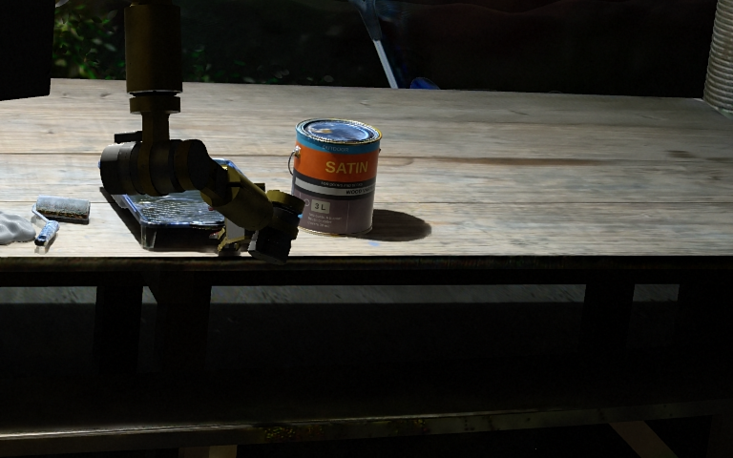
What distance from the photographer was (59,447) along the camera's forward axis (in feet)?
12.941

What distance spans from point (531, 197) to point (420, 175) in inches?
8.81

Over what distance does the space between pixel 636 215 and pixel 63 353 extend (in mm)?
1590

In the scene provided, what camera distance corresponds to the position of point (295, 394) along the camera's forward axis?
420.0 cm

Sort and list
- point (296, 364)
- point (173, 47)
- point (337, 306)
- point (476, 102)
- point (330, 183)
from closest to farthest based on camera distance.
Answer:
point (173, 47) → point (330, 183) → point (476, 102) → point (296, 364) → point (337, 306)

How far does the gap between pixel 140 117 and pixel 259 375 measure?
70.6cm

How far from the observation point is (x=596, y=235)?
4295 millimetres

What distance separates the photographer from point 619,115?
16.974ft

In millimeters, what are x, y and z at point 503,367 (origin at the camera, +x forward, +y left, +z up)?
(4407, -255, -258)

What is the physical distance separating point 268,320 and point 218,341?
8.98 inches

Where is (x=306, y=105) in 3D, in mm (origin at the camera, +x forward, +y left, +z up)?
(4972, 125, 259)

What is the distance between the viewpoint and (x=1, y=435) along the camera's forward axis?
392.5 cm

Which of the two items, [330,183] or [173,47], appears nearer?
[173,47]

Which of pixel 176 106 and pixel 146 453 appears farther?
pixel 146 453

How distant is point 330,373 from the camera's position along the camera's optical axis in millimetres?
4308

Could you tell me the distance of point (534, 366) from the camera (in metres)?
4.425

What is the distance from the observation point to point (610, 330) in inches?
206.00
